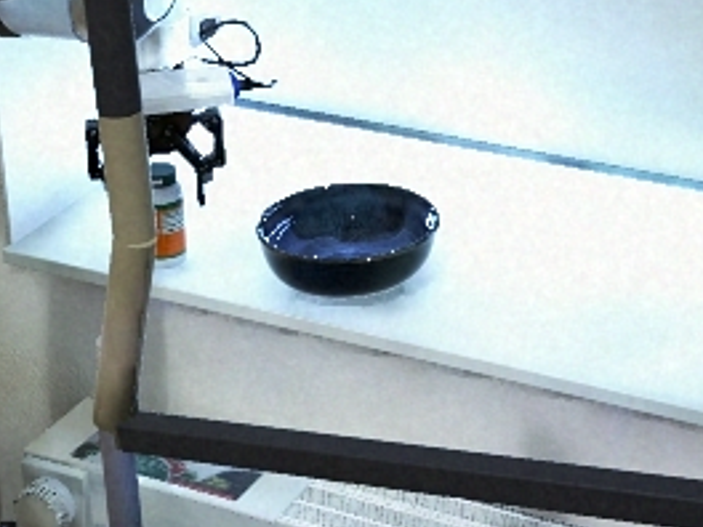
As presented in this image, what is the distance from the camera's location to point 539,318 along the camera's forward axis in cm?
207.9

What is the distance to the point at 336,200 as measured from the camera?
2.219 meters

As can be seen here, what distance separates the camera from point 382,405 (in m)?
2.109

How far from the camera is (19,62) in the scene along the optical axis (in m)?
2.198

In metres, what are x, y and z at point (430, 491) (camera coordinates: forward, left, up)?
(1.144, -0.043, -0.123)

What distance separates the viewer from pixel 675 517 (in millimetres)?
1060

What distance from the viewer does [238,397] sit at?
219.6cm

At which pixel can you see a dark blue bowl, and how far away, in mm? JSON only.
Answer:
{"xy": [339, 238], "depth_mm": 2210}

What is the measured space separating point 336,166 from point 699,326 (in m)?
0.537

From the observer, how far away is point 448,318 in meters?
2.083

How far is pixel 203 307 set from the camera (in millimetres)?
2145

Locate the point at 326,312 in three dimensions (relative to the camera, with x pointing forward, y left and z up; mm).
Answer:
(2099, 25, -49)
